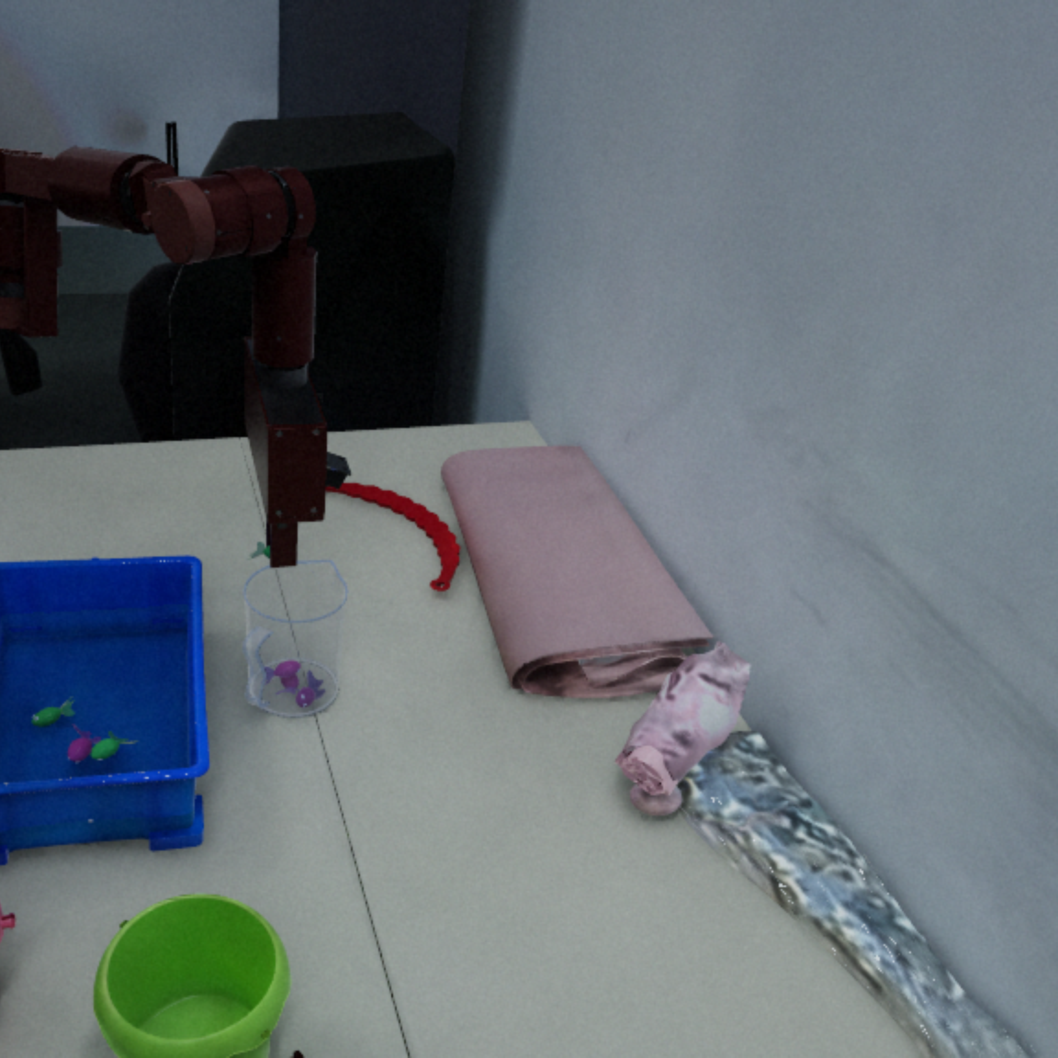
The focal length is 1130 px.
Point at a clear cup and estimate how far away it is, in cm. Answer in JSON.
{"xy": [291, 630], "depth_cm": 98.4}
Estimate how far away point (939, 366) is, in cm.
81.5
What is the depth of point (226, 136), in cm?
200.4
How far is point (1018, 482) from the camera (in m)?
0.753
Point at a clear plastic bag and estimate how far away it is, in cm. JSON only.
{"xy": [735, 799], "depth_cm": 99.1}
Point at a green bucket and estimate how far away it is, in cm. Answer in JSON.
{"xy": [166, 981], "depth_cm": 77.5}
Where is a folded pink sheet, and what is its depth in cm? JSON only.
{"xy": [585, 564], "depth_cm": 122.5}
